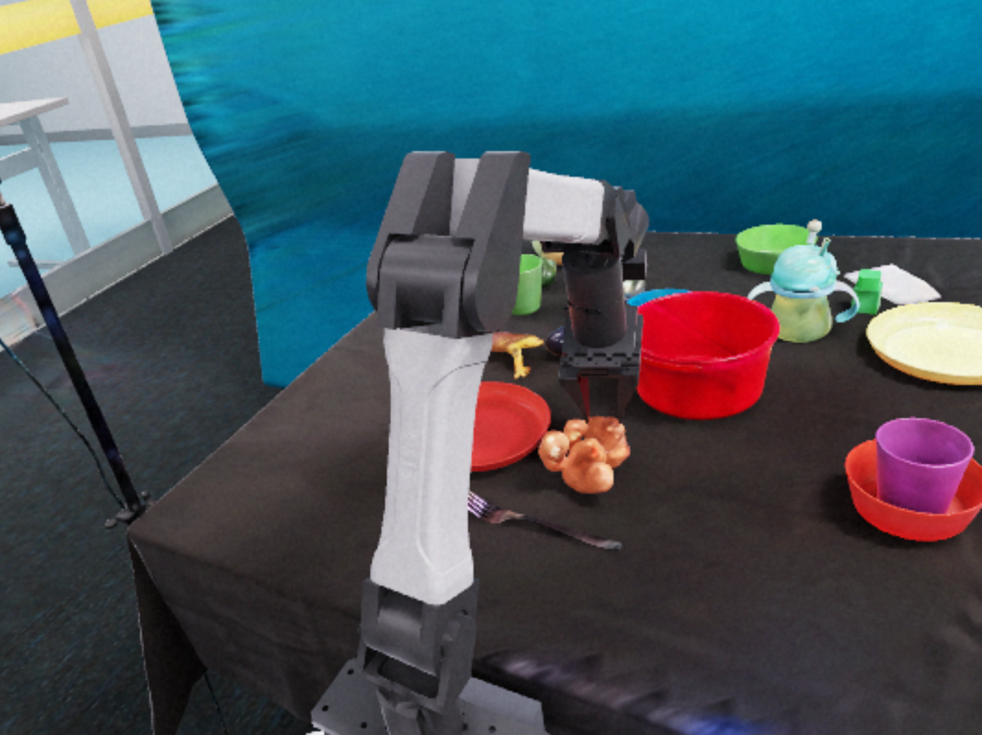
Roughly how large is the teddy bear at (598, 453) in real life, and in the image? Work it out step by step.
True span: about 9.5 cm
Endpoints: (543, 462), (629, 449)
Span in pixels = sqrt((629 - 543)^2 + (462 - 449)^2) = 87 px
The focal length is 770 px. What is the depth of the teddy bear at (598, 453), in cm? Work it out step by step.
Distance = focal length * true span / span in pixels = 770 * 9.5 / 87 = 84.1 cm
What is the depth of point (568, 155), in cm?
143.9
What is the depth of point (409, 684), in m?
0.587
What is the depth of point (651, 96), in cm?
129.4
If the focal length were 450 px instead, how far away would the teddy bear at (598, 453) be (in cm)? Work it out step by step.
Distance = focal length * true span / span in pixels = 450 * 9.5 / 87 = 49.1 cm
